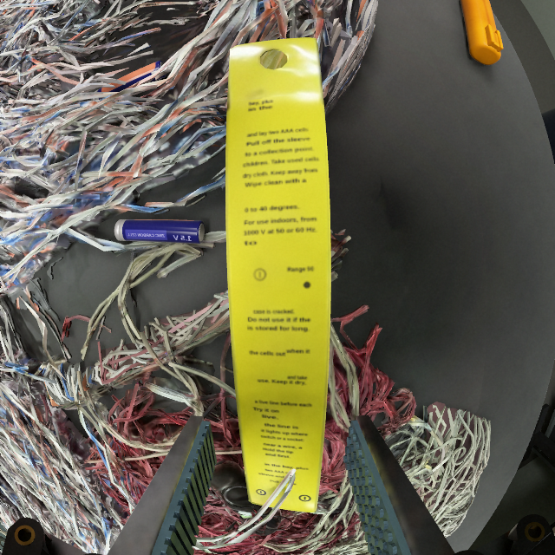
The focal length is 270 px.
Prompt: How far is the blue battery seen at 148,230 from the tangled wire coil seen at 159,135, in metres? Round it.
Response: Around 0.04 metres

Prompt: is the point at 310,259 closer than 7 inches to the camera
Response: Yep

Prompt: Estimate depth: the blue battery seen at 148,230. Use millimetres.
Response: Around 110 millimetres

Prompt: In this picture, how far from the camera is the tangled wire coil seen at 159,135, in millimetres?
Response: Around 81 millimetres

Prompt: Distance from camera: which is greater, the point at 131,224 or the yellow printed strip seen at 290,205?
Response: The point at 131,224

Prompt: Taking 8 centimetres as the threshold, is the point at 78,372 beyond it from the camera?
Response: Yep

